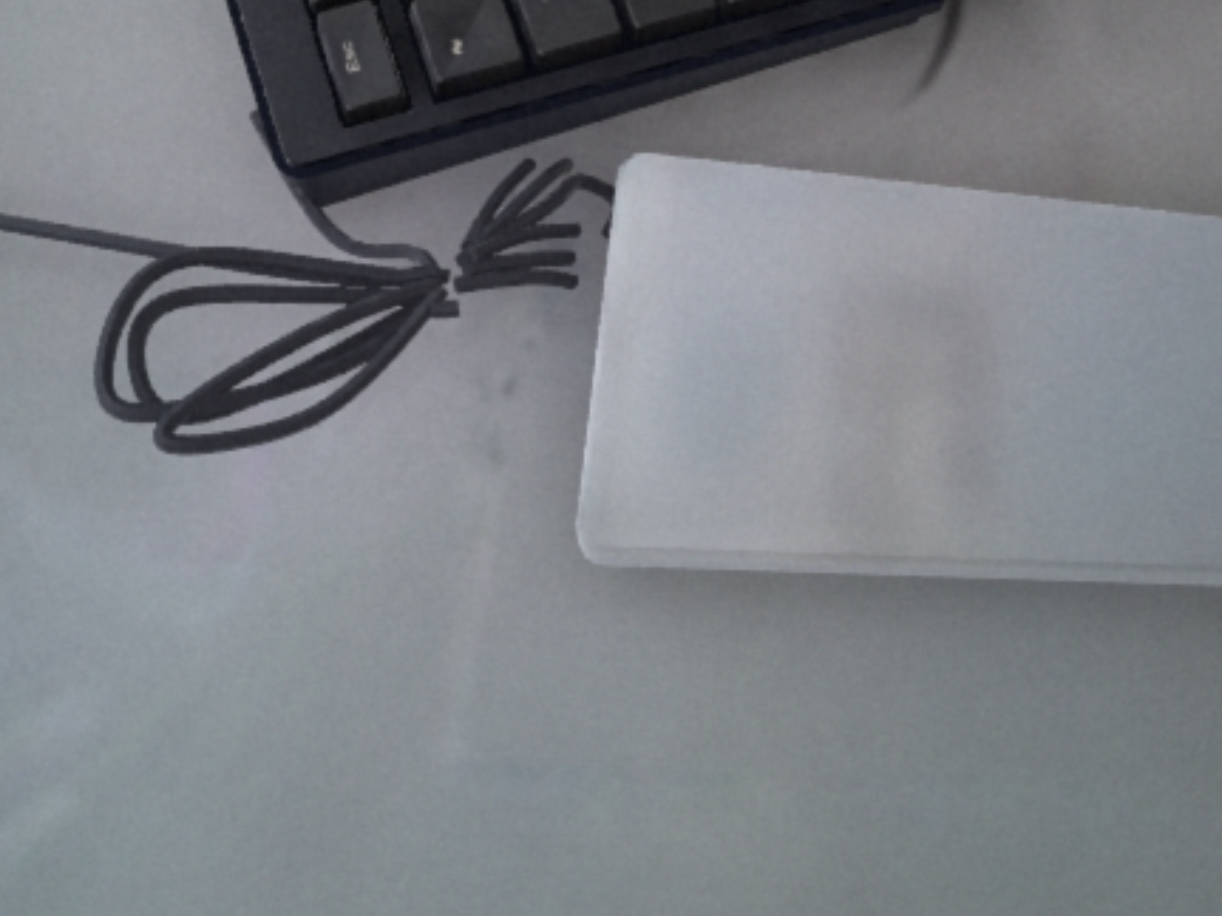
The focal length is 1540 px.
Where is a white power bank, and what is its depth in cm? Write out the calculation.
Position in the image: (766, 313)
Edge pixels: (1032, 578), (1044, 198)
Span in the image = √((1044 - 1032)² + (578 - 198)²) = 380 px
True span ≈ 6.5 cm
Depth = focal length × true span / span in the image = 1540 × 6.5 / 380 = 26.3 cm
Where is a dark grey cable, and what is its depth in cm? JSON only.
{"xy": [180, 256], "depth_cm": 24.2}
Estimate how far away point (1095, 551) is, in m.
0.252
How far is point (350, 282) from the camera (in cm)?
25.3
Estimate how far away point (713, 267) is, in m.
0.263
